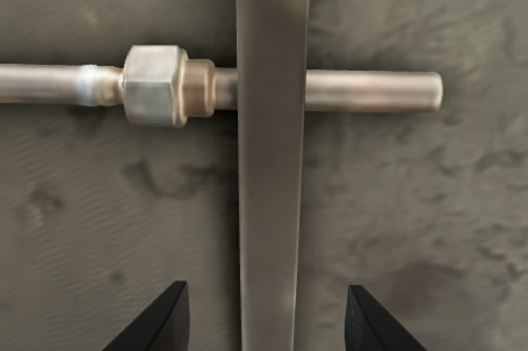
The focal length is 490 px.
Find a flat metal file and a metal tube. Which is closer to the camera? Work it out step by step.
Flat metal file: at (264, 253), depth: about 16.8 cm
Metal tube: at (165, 97), depth: about 14.4 cm
Depths: 14.4 < 16.8
Closer to the camera: metal tube
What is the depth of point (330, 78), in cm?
15.0
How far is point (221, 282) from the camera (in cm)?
18.9
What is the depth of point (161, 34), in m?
0.166
